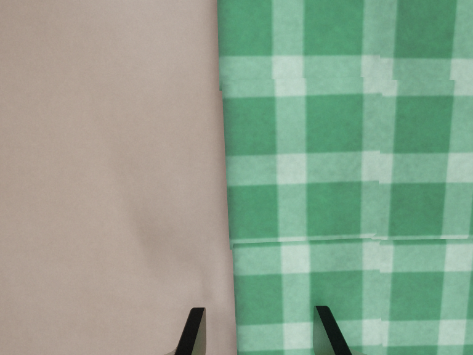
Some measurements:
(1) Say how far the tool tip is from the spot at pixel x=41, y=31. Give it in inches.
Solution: 6.5
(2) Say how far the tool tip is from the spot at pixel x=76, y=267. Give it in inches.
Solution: 3.7
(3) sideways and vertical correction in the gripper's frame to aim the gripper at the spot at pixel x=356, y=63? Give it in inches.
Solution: right by 1.7 / up by 4.6
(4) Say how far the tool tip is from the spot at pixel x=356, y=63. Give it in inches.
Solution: 4.9
